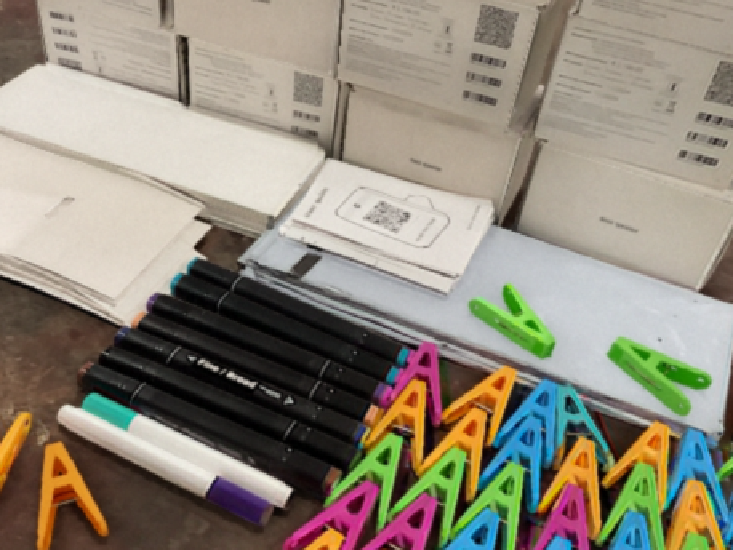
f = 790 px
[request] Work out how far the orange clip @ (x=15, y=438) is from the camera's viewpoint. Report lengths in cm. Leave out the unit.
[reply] 39.1
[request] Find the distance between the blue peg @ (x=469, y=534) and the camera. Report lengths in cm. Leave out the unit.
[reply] 38.1
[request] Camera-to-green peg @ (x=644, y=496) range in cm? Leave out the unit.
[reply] 41.1
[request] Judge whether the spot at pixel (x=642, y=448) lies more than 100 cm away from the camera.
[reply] nope
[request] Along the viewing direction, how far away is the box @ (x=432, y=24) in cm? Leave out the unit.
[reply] 49.6
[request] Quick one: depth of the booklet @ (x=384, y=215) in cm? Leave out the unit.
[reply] 54.3
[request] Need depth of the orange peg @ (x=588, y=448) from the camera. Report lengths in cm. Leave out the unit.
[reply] 42.9
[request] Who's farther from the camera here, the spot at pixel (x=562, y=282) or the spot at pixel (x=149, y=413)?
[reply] spot at pixel (x=562, y=282)
